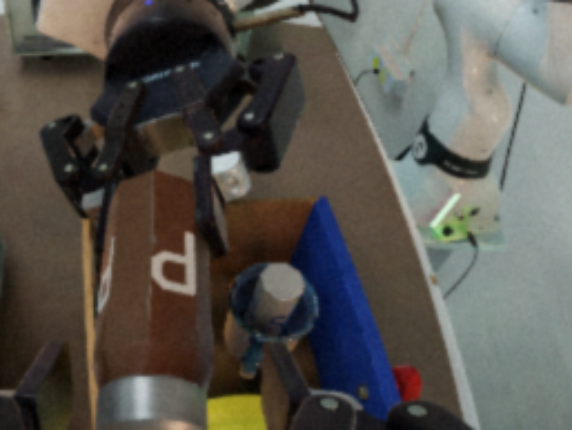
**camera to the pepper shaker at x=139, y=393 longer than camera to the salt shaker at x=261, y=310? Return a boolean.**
false

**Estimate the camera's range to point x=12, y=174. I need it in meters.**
Maybe 0.525 m.

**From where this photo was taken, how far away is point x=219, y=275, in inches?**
It's roughly 19.4 in from the lens.

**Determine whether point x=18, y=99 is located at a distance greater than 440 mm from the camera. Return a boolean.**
true

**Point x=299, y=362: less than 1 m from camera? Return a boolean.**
true

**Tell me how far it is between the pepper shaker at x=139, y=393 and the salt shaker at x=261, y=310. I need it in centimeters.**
Approximately 28.1 cm.

